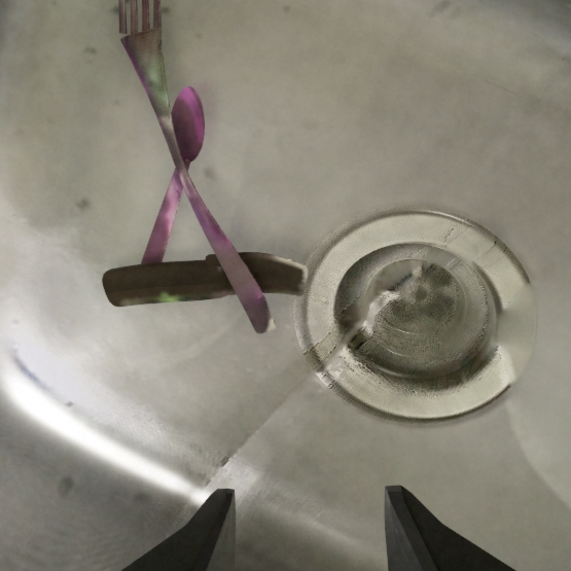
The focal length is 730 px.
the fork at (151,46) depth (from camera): 340 millimetres.
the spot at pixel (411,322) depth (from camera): 419 millimetres.
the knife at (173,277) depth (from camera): 384 millimetres.
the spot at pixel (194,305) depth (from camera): 403 millimetres.
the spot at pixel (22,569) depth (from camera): 380 millimetres.
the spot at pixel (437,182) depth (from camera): 346 millimetres.
